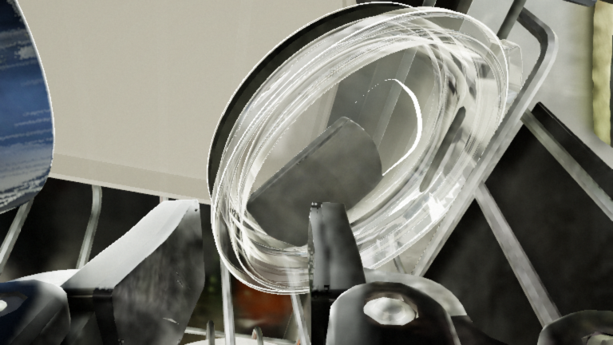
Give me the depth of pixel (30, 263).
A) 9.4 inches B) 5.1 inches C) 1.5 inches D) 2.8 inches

A)

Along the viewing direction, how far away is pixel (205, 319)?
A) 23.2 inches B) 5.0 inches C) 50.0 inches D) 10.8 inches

D)

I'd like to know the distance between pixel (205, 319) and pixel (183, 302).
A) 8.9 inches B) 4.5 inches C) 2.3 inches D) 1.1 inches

A)

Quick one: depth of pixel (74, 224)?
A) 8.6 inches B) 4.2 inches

A)

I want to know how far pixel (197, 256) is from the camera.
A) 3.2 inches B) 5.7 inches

A)

